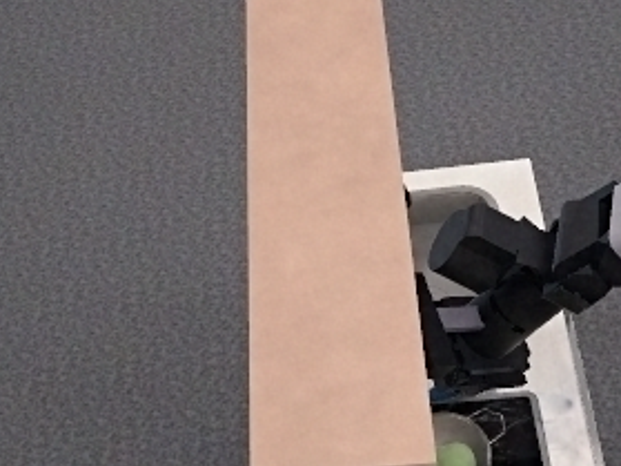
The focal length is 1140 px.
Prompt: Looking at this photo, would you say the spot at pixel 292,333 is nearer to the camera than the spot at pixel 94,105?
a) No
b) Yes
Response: b

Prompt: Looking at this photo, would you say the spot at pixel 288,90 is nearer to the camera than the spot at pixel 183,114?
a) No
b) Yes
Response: b

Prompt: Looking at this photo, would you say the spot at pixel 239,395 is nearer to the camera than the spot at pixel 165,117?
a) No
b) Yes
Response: b

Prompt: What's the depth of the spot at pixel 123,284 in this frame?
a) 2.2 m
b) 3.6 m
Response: a

